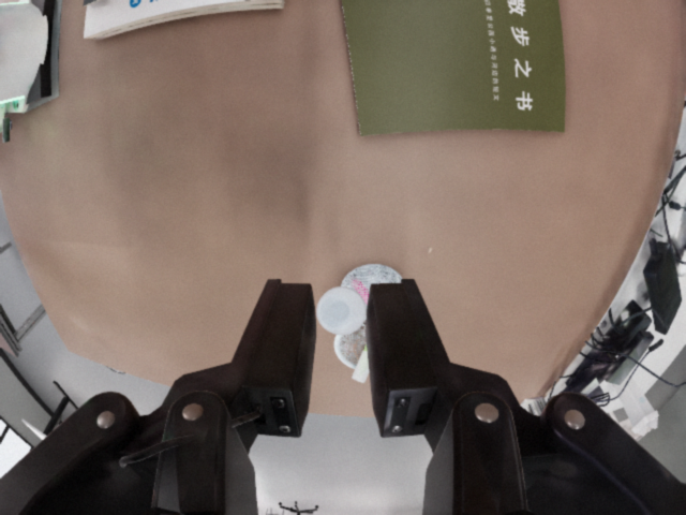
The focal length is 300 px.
- Not the pixel distance, the real one: how far is the surface at (546, 192) from the book at (224, 9)?
- ~16.2 inches.
- How far away from the viewer does the book at (224, 9) sit?
- ~8.0 inches.
- How far off is the surface at (407, 156) from whoever took this picture?
- ~11.6 inches.
- Distance from the surface at (407, 156) to the surface at (570, 357)?
- ~21.4 inches.
- For this image, is the surface at (253, 76) less than 4.2 inches away from the camera?
- No.
- Let me know the depth of the surface at (546, 192).
- ~12.0 inches.
- Determine whether the surface at (493, 42) is positioned farther from the camera than the surface at (570, 357).
- No.
- camera to the surface at (355, 239) distance pls
- ~13.6 inches.
